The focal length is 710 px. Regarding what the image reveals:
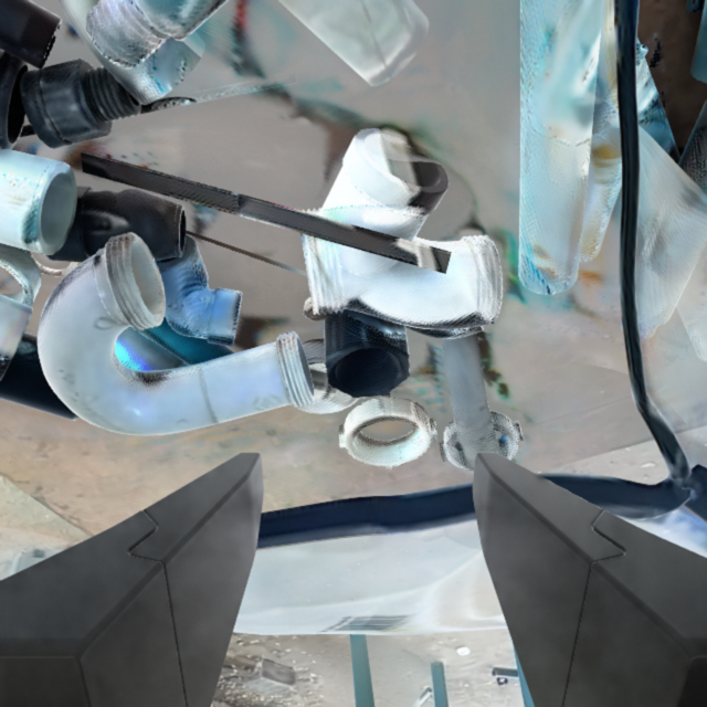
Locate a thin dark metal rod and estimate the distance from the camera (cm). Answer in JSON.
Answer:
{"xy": [240, 207], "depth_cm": 29.7}

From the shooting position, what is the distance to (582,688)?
3.54 inches

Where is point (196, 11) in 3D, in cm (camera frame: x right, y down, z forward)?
(-4.7, -10.2, 21.0)

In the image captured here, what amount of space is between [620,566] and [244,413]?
0.29 meters

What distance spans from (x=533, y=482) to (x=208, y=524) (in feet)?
0.17

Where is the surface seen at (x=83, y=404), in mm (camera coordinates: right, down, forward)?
(-126, 24, 328)

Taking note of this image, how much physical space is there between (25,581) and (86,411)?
0.27 m

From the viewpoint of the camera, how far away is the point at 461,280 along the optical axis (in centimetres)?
31.8

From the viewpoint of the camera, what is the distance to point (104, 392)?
0.33 m

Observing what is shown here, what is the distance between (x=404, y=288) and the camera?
0.31 metres

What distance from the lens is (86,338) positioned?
0.29 m

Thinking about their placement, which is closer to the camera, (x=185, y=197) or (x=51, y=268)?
(x=185, y=197)

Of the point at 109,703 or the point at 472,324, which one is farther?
the point at 472,324

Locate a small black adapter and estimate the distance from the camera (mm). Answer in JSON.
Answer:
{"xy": [50, 98], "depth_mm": 260}

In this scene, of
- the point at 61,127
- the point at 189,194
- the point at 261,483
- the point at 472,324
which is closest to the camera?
the point at 261,483

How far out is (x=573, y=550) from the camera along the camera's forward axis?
90 mm

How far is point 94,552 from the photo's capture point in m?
0.09

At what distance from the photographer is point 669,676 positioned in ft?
0.23

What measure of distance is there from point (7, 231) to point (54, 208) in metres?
0.03
